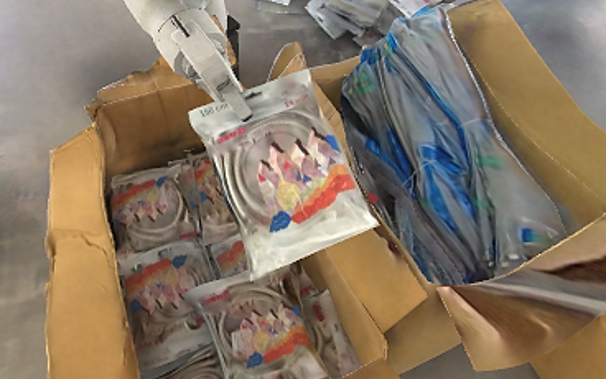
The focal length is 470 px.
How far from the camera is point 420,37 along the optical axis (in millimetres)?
1040

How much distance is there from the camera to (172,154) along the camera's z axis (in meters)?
1.109

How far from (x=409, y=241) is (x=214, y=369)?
0.507m

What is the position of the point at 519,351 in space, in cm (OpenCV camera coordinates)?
(35.0, 26.2, 75.0)

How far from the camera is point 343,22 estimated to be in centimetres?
148.7

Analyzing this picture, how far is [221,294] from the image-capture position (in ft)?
2.849

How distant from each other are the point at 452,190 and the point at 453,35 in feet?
1.198

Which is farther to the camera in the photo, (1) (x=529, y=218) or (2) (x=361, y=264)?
(1) (x=529, y=218)

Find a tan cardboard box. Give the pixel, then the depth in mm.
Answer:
(498, 315), 765 mm

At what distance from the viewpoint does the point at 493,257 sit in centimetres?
93.7

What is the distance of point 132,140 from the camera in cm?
103.1

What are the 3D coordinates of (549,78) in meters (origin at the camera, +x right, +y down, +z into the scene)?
(0.565, -0.255, 1.058)

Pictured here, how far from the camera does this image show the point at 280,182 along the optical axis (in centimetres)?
61.3

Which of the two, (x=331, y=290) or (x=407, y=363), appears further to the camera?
(x=331, y=290)

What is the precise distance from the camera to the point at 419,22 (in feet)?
3.413

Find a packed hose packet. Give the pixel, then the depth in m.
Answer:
(134, 215), 1.002 m

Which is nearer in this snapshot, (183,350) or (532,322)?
(532,322)

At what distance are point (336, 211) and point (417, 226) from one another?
0.498m

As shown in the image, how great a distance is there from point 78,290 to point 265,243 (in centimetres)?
34.5
